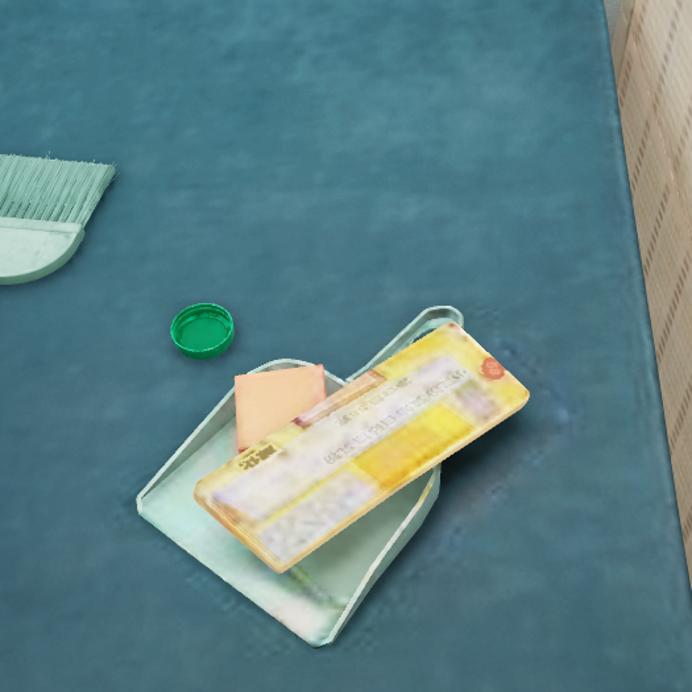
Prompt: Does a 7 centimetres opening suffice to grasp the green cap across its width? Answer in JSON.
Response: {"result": true}

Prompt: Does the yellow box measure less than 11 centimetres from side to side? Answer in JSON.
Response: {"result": true}

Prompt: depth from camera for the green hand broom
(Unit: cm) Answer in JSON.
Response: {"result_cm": 76.2}

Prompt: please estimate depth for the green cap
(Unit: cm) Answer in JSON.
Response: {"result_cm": 70.8}

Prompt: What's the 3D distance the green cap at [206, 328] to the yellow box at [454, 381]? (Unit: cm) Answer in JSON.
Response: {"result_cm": 17.7}

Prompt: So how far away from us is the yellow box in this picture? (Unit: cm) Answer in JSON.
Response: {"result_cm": 62.4}

